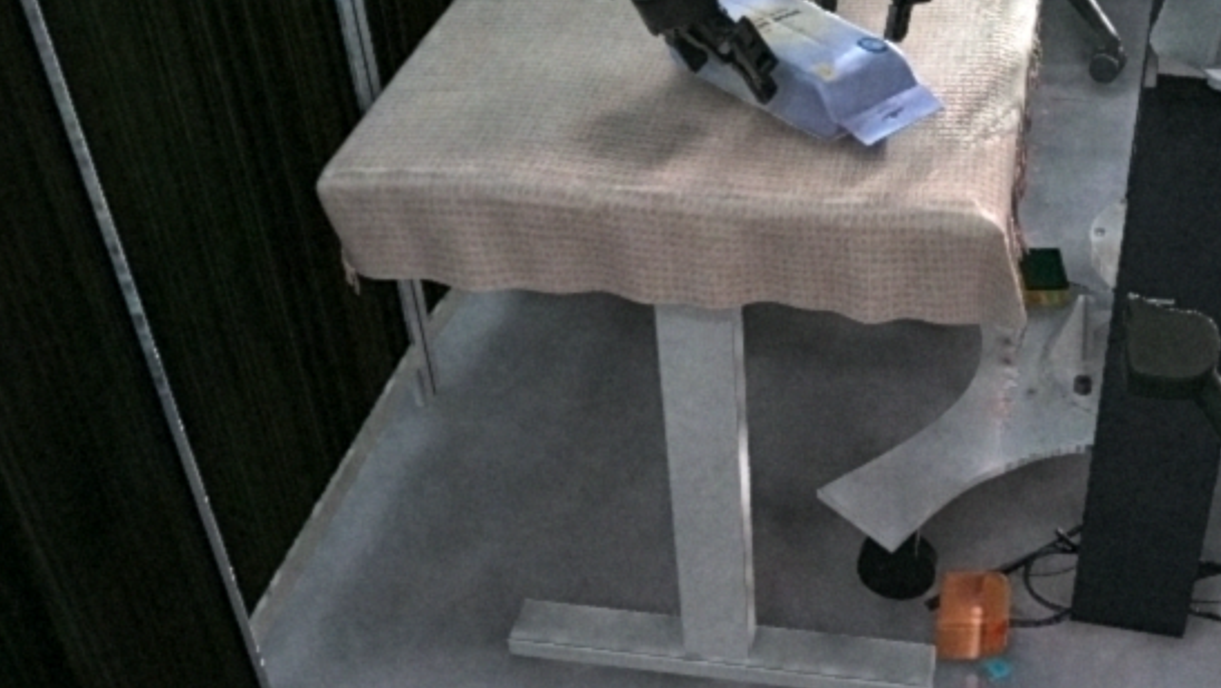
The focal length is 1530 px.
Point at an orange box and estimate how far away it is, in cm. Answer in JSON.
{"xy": [974, 599], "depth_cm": 187.1}
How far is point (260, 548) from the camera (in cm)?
179.7
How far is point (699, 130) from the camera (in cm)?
140.3
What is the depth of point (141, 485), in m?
1.495
